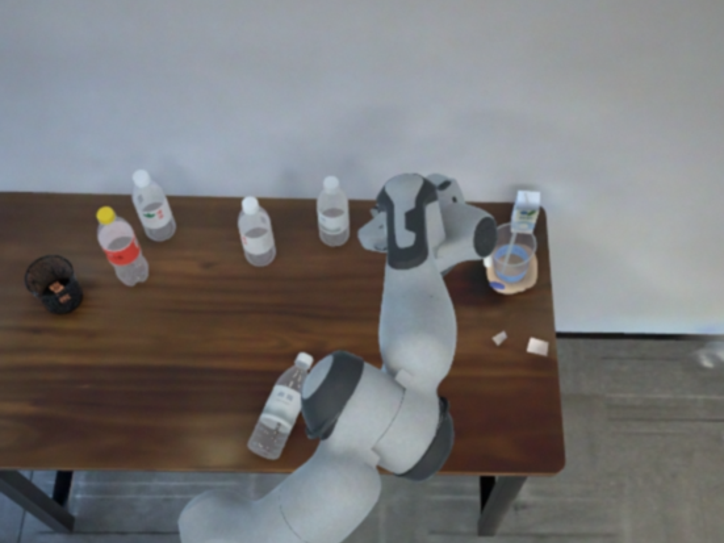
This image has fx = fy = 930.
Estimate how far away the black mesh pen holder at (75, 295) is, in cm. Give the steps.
Physical size: about 9.4 cm
Edges: (39, 300), (72, 268)
Apparent size = sqrt((72 - 39)^2 + (300 - 268)^2) = 46 px
Depth = focal length * physical size / apparent size = 930 * 9.4 / 46 = 190.0 cm
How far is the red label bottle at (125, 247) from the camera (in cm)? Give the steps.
Physical size: about 6.3 cm
Edges: (107, 257), (137, 242)
Apparent size = sqrt((137 - 107)^2 + (257 - 242)^2) = 34 px
Depth = focal length * physical size / apparent size = 930 * 6.3 / 34 = 172.3 cm
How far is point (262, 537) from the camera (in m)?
1.22
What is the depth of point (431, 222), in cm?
150.3
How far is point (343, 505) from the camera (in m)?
1.16
